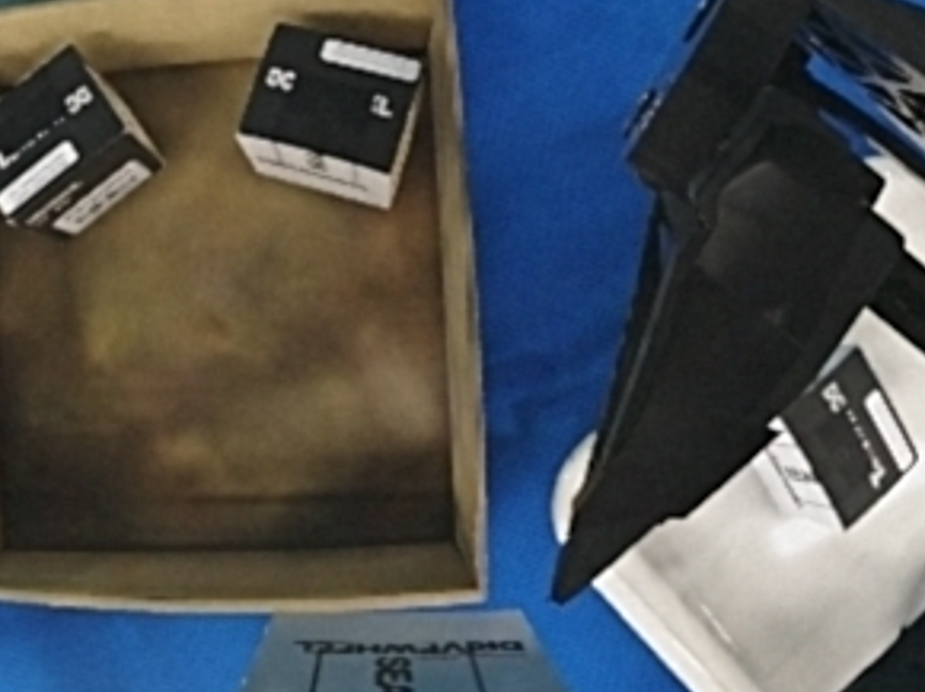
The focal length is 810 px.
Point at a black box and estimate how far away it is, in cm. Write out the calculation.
Position in the image: (342, 113)
Edges: (252, 90), (410, 134)
Apparent span = √((410 - 252)² + (134 - 90)²) = 164 px
Physical span ≈ 5.9 cm
Depth = focal length × physical span / apparent span = 810 × 5.9 / 164 = 29.1 cm
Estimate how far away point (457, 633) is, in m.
0.164
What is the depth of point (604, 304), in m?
0.336
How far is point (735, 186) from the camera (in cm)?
8.5
